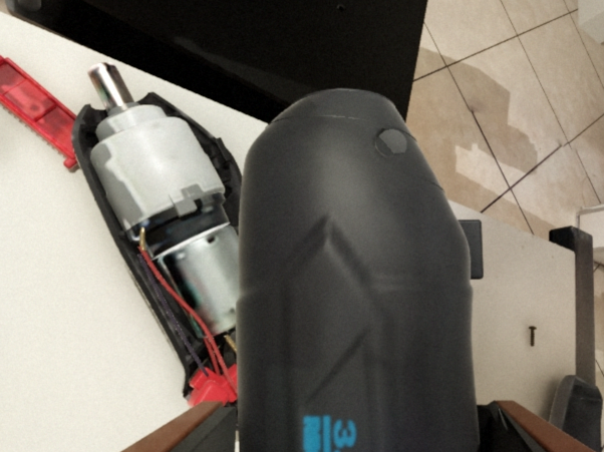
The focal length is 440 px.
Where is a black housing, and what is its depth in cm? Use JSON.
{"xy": [372, 402], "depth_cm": 6.8}
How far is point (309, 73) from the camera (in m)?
0.56
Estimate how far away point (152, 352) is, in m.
0.16
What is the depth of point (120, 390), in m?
0.16
